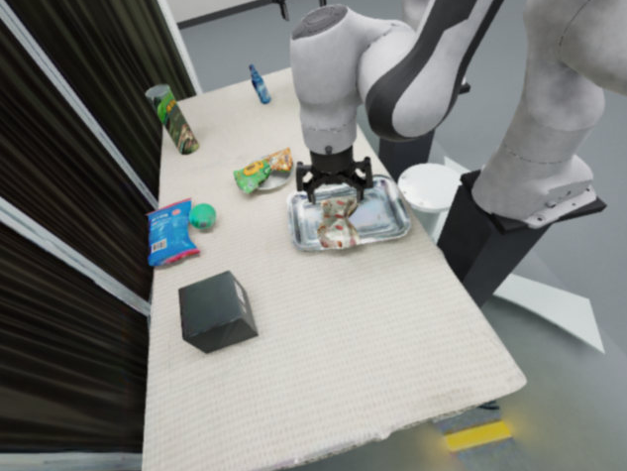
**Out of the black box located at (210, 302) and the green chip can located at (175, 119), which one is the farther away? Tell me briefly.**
The green chip can is deeper.

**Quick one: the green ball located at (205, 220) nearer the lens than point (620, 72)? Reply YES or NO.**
NO.

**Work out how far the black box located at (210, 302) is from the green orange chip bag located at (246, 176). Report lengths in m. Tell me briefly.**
~0.372 m

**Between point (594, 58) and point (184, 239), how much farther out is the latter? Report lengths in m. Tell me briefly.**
0.312 m farther.

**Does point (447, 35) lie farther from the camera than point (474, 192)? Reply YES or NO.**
NO.

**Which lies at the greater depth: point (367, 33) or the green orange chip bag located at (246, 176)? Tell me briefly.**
The green orange chip bag located at (246, 176) is further away.

